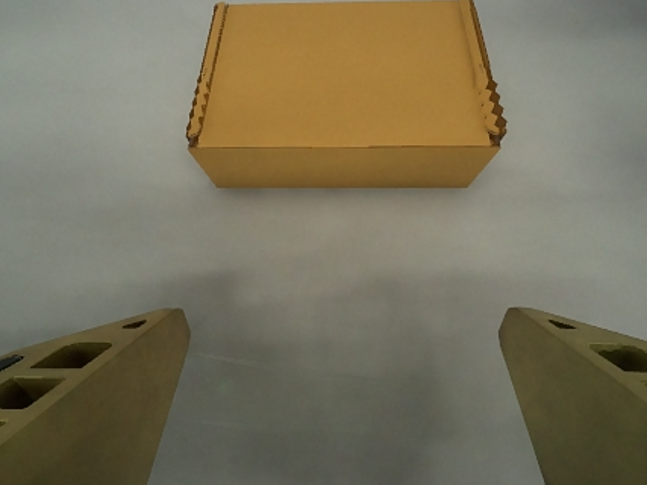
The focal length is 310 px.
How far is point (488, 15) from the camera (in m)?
0.234
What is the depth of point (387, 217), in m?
0.174
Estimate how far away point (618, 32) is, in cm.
22.2
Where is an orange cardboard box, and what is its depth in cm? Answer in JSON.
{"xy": [425, 102], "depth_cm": 15.1}
